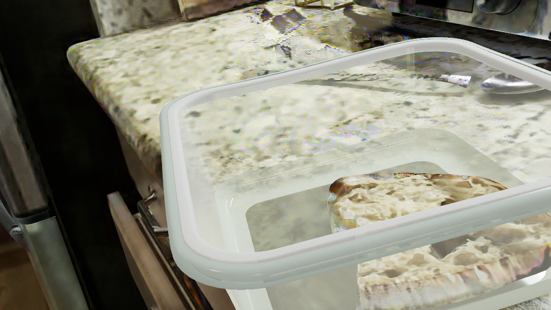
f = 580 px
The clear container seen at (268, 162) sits 31.1 cm from the camera.
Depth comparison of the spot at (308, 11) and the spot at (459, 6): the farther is the spot at (308, 11).
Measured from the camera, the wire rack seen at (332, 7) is 65.3 cm away.
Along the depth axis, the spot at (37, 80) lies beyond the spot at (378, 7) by 19.3 cm.
